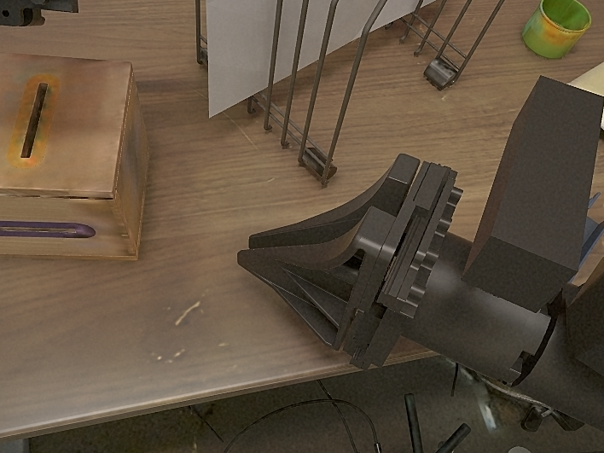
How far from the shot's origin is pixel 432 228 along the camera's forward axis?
20.4 centimetres

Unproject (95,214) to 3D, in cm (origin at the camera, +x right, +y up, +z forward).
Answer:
(-11.4, 0.7, 27.0)

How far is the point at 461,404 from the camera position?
3.908 ft

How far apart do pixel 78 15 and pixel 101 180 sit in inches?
9.68

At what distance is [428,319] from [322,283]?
0.065 metres

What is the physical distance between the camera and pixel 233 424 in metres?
1.095

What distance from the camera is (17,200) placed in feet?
0.831

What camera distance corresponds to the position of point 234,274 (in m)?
0.336

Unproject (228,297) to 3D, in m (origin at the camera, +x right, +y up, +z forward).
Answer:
(-0.049, -0.047, 0.328)

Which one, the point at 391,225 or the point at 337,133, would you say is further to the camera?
the point at 337,133

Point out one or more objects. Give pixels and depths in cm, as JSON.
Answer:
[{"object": "green cup", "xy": [565, 14], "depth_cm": 48.8}, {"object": "dark wire file holder", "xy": [314, 154], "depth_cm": 36.0}]

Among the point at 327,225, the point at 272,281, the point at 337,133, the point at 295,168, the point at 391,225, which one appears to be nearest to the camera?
the point at 391,225

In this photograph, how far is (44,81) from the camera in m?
0.273

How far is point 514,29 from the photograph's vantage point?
0.497 m

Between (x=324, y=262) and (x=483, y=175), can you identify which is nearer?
(x=324, y=262)

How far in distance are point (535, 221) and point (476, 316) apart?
79 mm

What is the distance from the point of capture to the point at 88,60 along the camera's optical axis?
285 millimetres

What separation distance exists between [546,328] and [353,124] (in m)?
0.246
